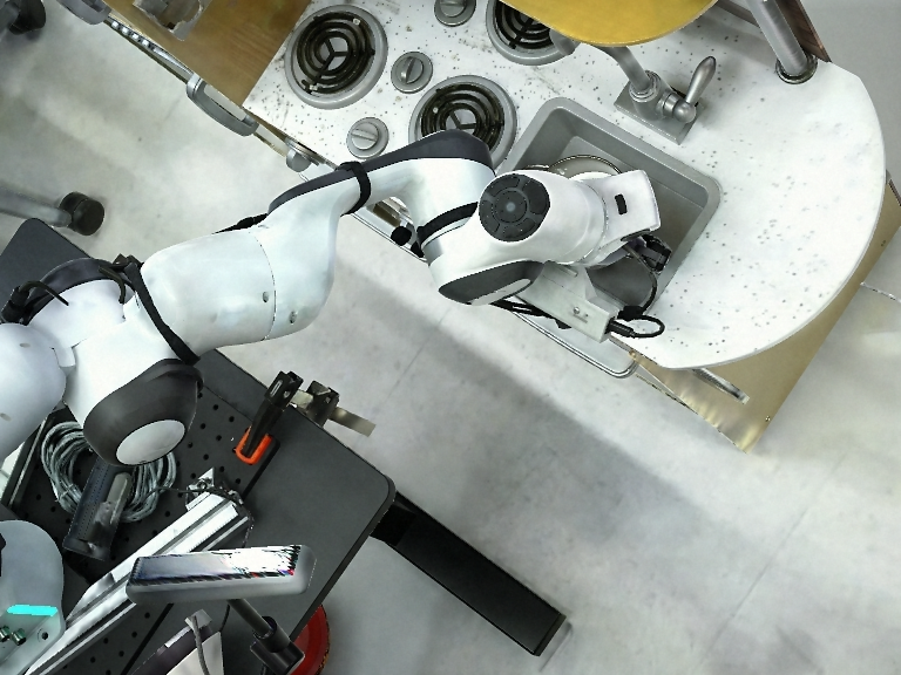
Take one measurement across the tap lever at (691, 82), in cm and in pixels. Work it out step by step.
Actual span ≈ 7.2 cm
Endpoints: (675, 118), (703, 58)
Apparent span = √((703 - 675)² + (118 - 58)²) = 66 px
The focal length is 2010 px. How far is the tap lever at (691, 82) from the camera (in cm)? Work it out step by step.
Depth = focal length · actual span / apparent span = 2010 · 7.2 / 66 = 219.3 cm
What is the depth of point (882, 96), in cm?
279.5
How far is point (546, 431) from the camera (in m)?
2.853
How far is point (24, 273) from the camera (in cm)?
238.2
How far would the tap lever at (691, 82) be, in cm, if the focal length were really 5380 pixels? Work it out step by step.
Depth = focal length · actual span / apparent span = 5380 · 7.2 / 66 = 586.9 cm
